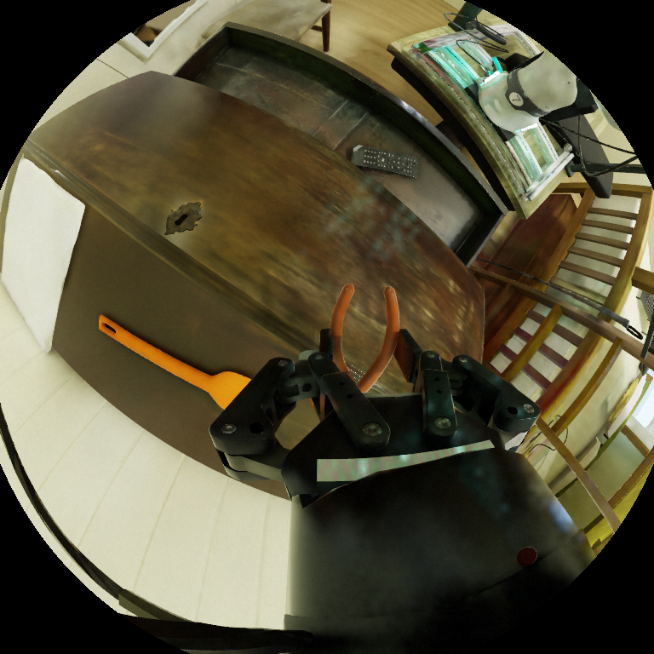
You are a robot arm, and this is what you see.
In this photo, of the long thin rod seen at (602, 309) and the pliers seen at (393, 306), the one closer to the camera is the pliers.
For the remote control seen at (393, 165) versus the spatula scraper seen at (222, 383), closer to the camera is the spatula scraper.
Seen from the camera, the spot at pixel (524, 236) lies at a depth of 102.9 centimeters.
